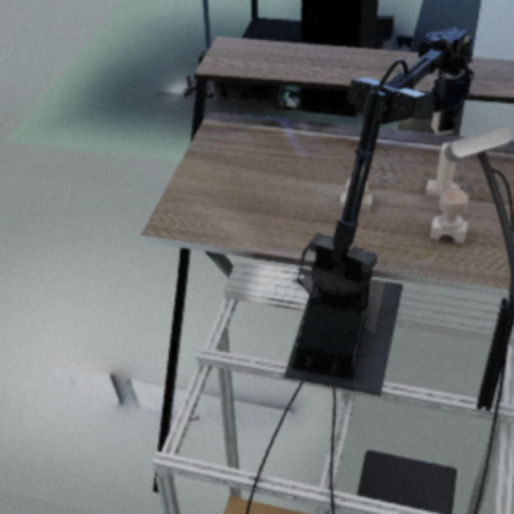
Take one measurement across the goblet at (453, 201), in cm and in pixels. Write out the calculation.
Real span ≈ 7.3 cm
Endpoints: (452, 228), (455, 187)
Apparent span = √((455 - 452)² + (228 - 187)²) = 41 px
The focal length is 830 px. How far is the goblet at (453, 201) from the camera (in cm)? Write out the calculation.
Depth = focal length · real span / apparent span = 830 · 7.3 / 41 = 147.8 cm
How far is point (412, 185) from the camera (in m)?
1.640
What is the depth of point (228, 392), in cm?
154.4
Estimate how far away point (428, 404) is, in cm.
126.4
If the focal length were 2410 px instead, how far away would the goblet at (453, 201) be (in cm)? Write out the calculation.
Depth = focal length · real span / apparent span = 2410 · 7.3 / 41 = 429.1 cm
